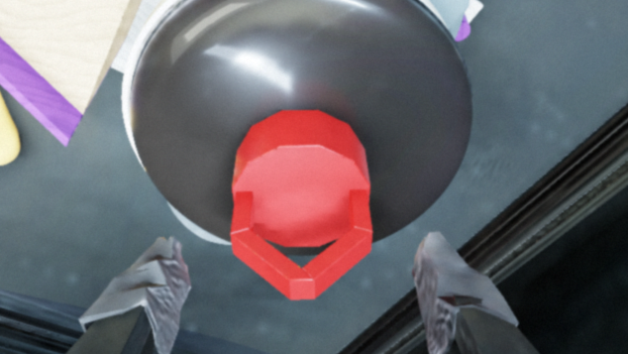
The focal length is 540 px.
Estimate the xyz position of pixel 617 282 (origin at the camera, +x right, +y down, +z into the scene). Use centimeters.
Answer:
(13.7, 4.7, 24.7)

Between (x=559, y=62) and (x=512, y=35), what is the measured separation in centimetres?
2.7

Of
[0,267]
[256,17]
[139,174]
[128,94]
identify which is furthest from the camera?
[0,267]

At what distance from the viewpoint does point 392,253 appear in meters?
0.317

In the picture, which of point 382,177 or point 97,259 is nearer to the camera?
point 382,177

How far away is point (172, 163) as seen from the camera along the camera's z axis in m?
0.178

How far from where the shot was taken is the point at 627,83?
24.5 centimetres

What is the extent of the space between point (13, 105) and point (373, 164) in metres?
0.177

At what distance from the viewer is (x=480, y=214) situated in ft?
0.974

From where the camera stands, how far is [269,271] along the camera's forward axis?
0.137 meters

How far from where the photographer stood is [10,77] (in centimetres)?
17.0

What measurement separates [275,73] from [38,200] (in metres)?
0.194

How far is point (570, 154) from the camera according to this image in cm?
27.2

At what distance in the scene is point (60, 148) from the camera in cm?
26.4

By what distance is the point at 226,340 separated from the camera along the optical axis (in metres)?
0.375

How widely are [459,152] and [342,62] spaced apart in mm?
53

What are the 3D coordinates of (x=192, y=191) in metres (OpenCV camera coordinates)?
(-0.042, 0.005, 0.186)

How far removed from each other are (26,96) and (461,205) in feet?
0.703

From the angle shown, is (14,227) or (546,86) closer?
(546,86)

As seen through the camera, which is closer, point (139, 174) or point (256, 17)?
point (256, 17)

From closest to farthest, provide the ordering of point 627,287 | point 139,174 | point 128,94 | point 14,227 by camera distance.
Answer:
point 128,94 → point 627,287 → point 139,174 → point 14,227

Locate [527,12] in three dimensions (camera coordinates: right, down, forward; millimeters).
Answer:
(87, -67, 223)

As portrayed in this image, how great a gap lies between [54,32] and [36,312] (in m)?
0.252
